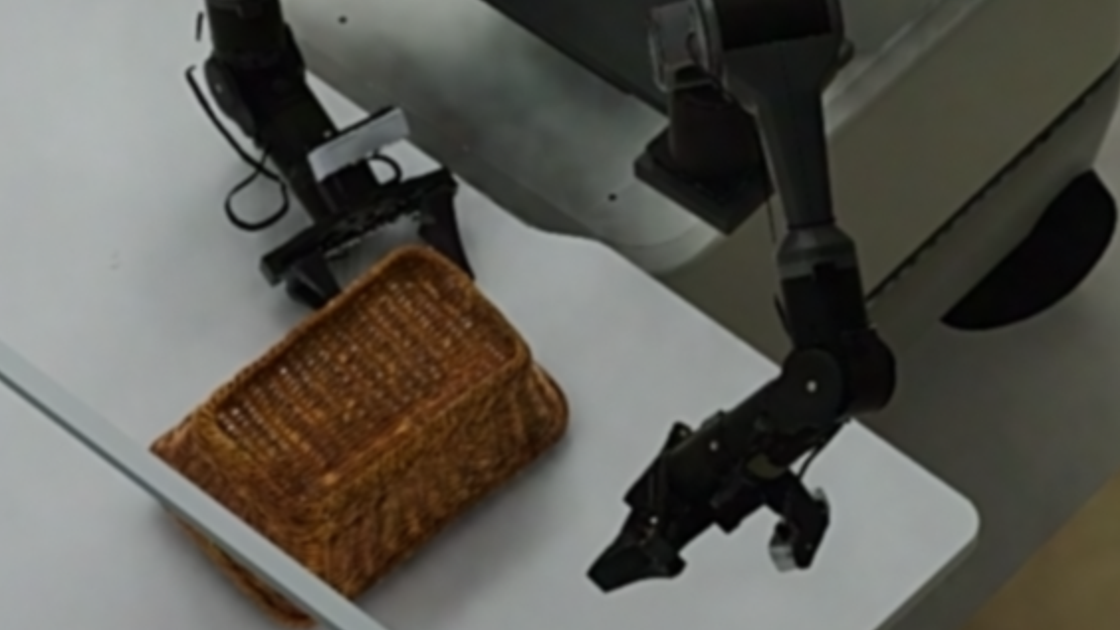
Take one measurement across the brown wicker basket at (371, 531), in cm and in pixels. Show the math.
Actual size ≈ 18.4 cm
Edges: (288, 333), (442, 530)
Apparent size = √((442 − 288)² + (530 − 333)²) = 250 px
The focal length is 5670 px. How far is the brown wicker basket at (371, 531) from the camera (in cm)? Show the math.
Depth = focal length × actual size ÷ apparent size = 5670 × 18.4 ÷ 250 = 417.3 cm
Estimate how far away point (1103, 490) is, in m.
5.130
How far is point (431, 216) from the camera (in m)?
4.276
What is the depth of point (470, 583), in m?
4.119
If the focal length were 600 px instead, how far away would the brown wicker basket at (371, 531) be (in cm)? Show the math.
Depth = focal length × actual size ÷ apparent size = 600 × 18.4 ÷ 250 = 44.2 cm
